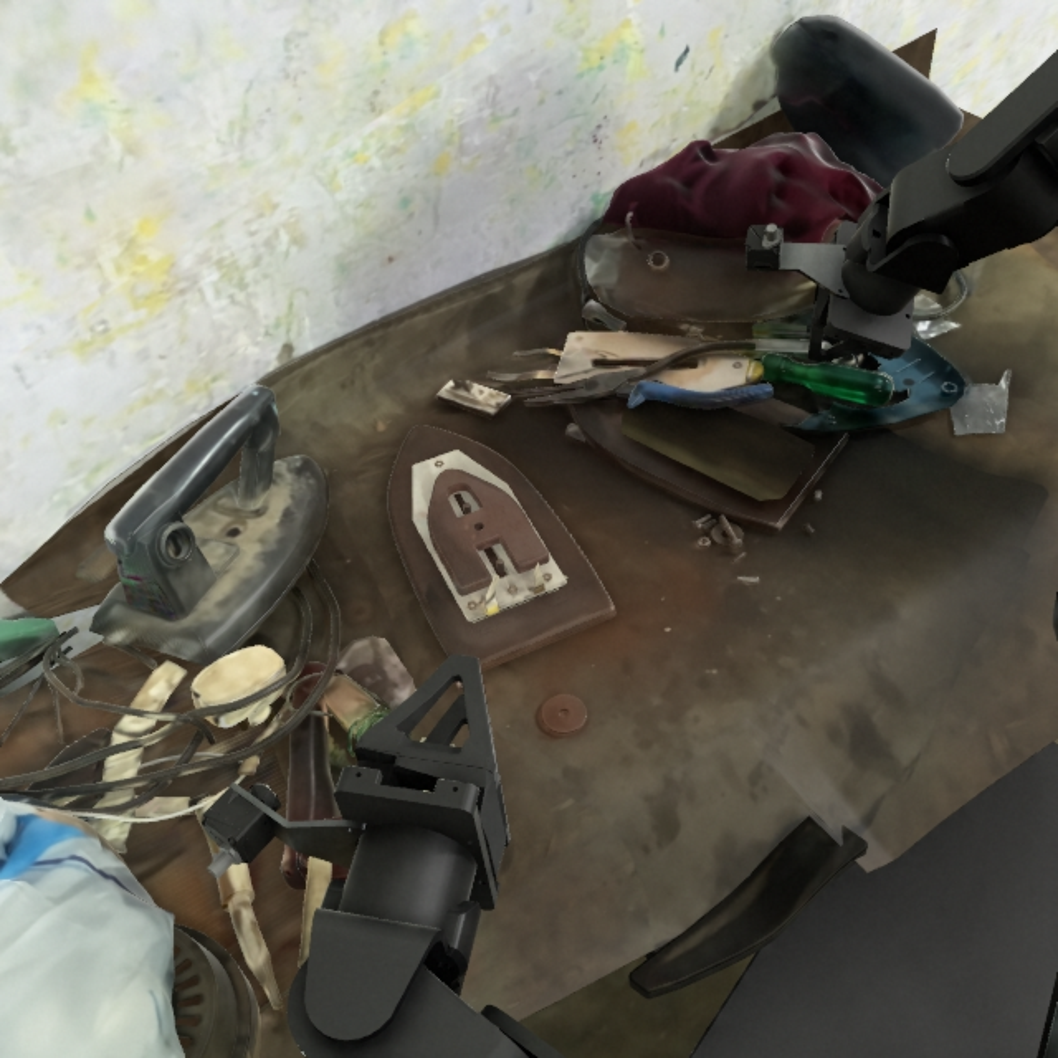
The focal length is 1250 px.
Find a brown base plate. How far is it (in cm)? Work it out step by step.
Location: (513, 632)
Endpoints: (408, 574), (548, 504)
Size in the image = √((548 - 408)² + (574 - 504)²) = 157 px
Actual size ≈ 12.1 cm
Distance from the camera = focal length · actual size / size in the image = 1250 · 12.1 / 157 = 96.3 cm
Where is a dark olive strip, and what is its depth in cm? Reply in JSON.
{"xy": [726, 453], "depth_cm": 96.4}
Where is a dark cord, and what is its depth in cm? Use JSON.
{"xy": [108, 810], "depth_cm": 76.1}
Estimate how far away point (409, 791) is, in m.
0.552
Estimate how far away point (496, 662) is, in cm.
86.9
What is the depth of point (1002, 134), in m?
0.797
